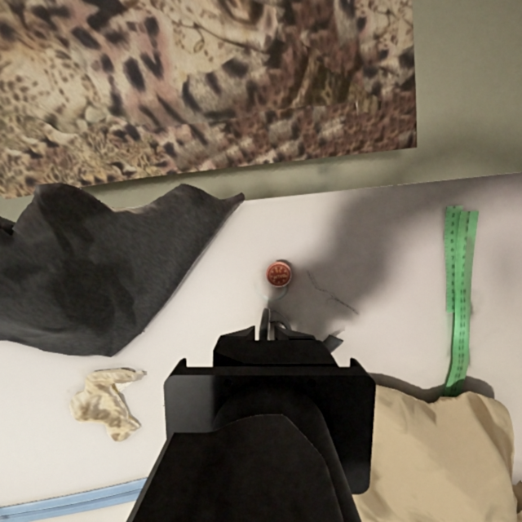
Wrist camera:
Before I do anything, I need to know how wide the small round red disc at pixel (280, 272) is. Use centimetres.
2.9 cm
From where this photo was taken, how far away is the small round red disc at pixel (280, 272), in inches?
7.4 in
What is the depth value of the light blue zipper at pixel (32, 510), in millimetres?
242 mm
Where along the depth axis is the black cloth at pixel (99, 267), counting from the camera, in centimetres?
18.9 cm
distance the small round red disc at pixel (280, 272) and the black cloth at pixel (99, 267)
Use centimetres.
21.0 cm
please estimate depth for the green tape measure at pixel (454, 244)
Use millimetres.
188 mm
